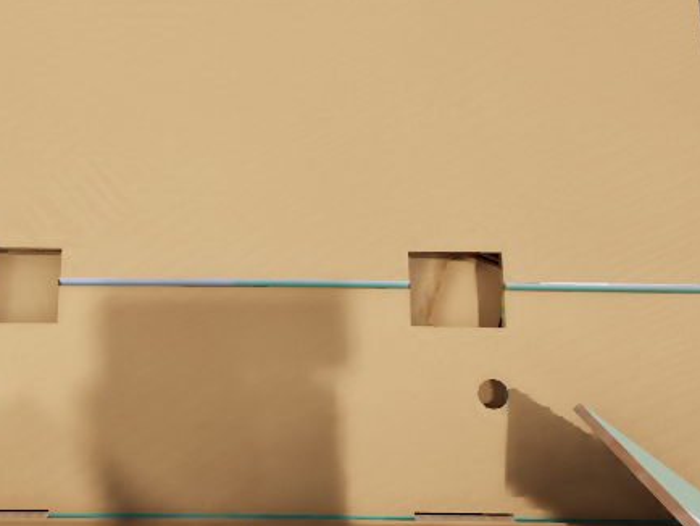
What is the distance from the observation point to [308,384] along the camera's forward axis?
18.1 centimetres

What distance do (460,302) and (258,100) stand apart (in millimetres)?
121

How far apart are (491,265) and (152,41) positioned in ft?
0.57

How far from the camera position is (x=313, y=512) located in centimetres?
16.9

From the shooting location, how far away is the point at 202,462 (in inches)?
6.53

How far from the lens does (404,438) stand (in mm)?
182

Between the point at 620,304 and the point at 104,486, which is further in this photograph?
the point at 620,304

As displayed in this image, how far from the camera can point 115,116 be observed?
0.20 m

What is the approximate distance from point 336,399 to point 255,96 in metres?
0.13

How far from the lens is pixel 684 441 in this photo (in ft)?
0.66

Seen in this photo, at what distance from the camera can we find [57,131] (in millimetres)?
190

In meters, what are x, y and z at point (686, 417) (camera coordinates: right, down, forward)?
(0.125, 0.062, 0.204)

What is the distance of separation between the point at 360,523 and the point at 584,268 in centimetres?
13.2

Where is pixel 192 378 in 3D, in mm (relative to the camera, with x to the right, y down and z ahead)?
(-60, 44, 173)

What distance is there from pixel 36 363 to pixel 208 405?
0.07 meters

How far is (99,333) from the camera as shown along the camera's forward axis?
171 mm

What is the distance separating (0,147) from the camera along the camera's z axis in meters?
0.18

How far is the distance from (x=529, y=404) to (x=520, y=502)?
0.04m

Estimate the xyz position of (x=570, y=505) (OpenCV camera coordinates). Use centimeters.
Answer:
(8.1, 9.3, 18.7)
